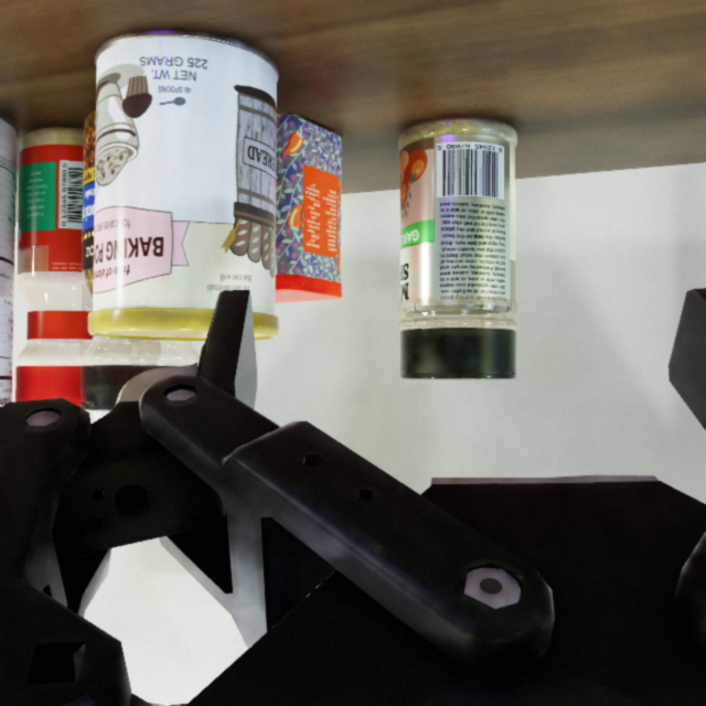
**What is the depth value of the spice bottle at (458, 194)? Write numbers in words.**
three hundred forty-eight millimetres

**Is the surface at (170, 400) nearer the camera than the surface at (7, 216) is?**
yes

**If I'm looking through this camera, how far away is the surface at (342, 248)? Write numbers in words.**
six hundred ten millimetres

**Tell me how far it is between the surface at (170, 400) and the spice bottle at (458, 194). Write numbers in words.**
two hundred fifty-eight millimetres

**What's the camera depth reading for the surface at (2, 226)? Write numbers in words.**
three hundred fifty millimetres

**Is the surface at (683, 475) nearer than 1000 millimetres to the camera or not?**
yes

